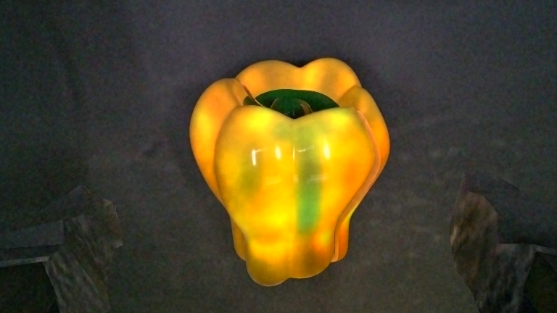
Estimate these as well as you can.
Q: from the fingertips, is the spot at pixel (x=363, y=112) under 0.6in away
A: No.
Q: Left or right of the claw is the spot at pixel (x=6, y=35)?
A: Left.
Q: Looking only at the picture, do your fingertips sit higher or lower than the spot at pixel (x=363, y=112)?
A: Lower.
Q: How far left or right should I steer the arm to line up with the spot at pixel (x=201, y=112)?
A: Left 2.1cm.
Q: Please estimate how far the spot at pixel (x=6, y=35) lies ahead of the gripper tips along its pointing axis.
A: 7.1cm.
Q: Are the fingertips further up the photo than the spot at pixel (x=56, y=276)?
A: Yes.
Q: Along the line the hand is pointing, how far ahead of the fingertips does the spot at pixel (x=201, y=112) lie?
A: 3.1cm.
